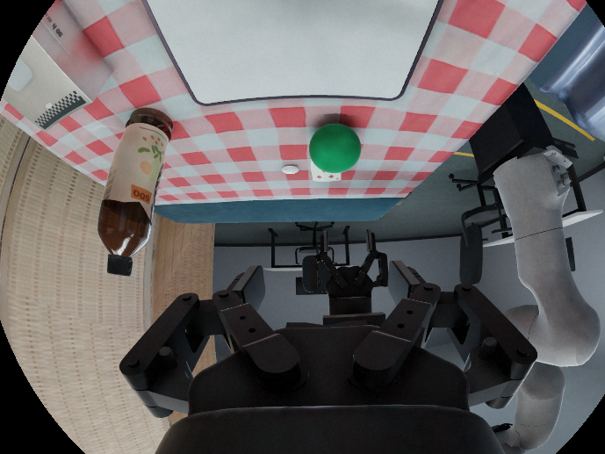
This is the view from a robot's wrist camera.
> How far should the jaws open to grab the green ball?
2.3 inches
